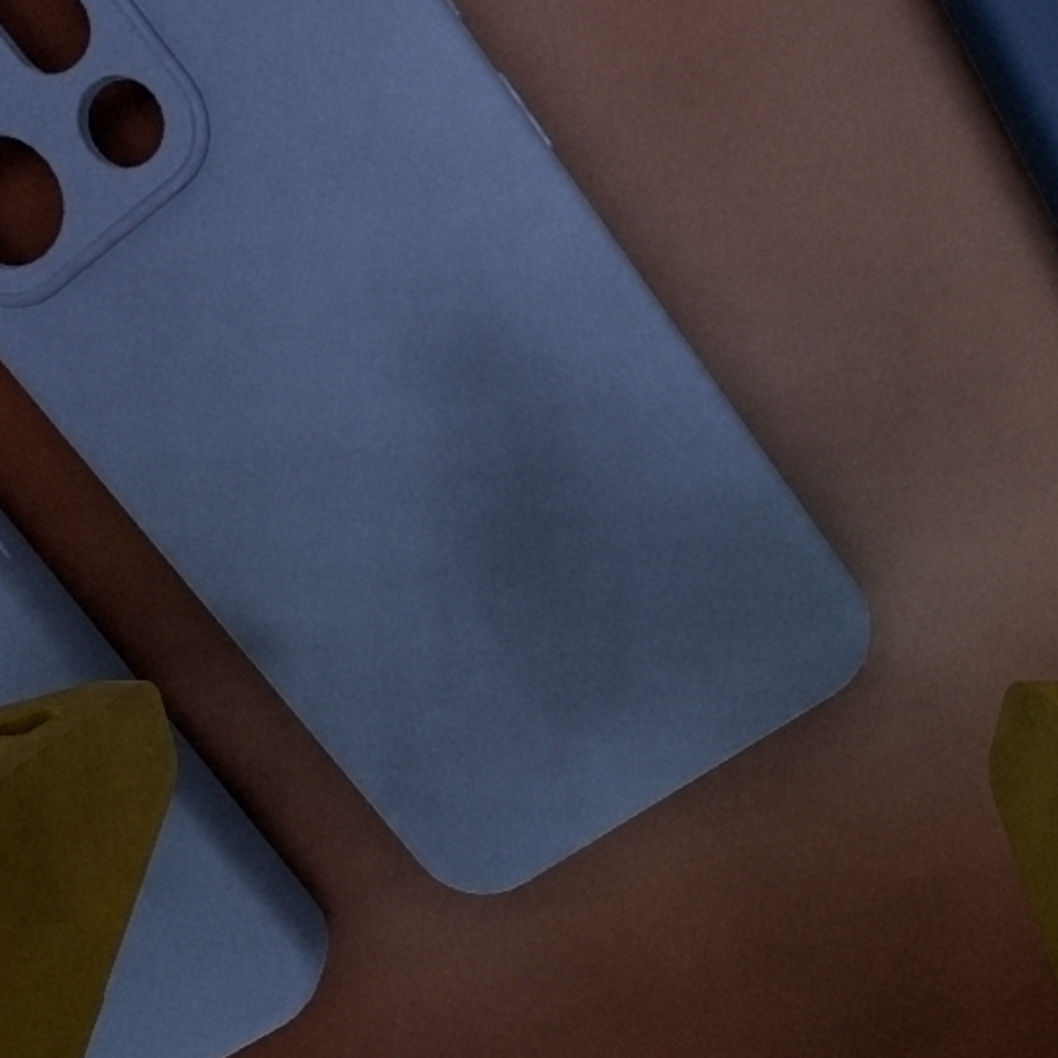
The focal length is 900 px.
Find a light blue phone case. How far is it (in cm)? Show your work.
Location: (339, 325)
Endpoints: (91, 467), (545, 133)
Apparent span = √((545 - 91)² + (467 - 133)²) = 564 px
Real span ≈ 7.2 cm
Depth = focal length · real span / apparent span = 900 · 7.2 / 564 = 11.5 cm
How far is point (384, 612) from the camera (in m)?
0.119
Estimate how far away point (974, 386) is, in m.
0.120
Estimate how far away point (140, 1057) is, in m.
0.135
